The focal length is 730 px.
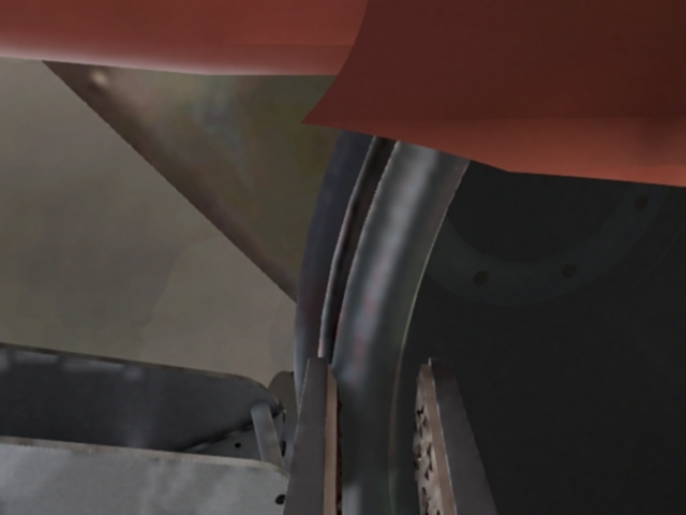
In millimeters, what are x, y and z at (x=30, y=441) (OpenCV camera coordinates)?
(-252, 148, 587)

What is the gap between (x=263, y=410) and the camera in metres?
0.773

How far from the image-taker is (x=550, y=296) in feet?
1.256

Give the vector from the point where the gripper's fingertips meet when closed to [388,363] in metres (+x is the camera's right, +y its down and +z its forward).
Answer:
(0.001, -0.012, -0.019)

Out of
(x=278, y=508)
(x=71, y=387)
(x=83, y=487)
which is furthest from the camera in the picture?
(x=71, y=387)

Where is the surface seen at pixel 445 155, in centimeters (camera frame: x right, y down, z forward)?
(1.8, -1.8, 12.7)

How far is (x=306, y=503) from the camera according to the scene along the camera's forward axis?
11.9cm

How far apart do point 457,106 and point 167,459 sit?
645 millimetres

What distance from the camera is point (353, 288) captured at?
0.141m

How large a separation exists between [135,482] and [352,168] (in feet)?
1.771

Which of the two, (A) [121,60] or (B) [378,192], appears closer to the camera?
(A) [121,60]

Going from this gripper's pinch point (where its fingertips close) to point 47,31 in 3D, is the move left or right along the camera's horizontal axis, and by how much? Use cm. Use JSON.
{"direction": "left", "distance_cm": 1.6}

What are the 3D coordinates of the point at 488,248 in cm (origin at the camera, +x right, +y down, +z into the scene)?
(7.1, -0.4, 35.5)

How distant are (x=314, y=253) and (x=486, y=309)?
224mm

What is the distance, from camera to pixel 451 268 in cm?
36.0

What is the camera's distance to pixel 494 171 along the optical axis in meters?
0.336

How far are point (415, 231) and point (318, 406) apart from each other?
0.039m

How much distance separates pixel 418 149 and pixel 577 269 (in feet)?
0.904

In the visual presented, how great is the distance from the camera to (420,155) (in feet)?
0.421

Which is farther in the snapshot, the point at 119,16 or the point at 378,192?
the point at 378,192

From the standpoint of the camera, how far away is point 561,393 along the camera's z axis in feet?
1.132

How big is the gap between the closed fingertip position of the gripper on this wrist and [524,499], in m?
0.153

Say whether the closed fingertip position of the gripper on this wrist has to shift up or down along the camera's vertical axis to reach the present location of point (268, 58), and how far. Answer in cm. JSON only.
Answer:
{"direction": "up", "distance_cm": 3.9}

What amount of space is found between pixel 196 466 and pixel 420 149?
558mm

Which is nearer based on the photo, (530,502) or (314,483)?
(314,483)

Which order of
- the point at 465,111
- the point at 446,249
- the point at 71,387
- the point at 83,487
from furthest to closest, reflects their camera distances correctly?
the point at 71,387
the point at 83,487
the point at 446,249
the point at 465,111

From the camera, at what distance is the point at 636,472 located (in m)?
0.314
